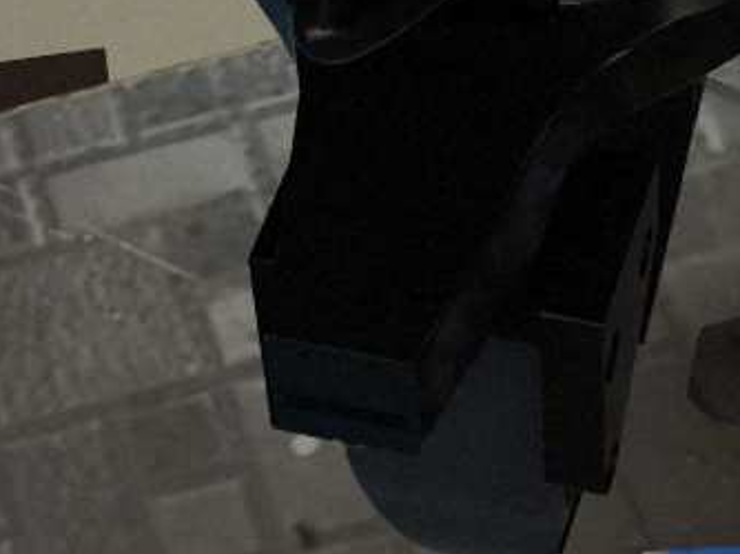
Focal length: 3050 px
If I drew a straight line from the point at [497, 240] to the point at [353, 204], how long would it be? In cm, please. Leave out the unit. 1.5
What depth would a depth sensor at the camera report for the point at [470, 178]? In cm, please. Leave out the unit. 30.1
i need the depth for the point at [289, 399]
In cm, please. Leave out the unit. 29.9
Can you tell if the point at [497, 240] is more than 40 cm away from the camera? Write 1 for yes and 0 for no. 0
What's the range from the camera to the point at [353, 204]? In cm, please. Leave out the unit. 30.0
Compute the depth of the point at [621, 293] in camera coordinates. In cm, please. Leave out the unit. 32.4
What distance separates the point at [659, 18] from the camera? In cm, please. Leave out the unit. 30.9
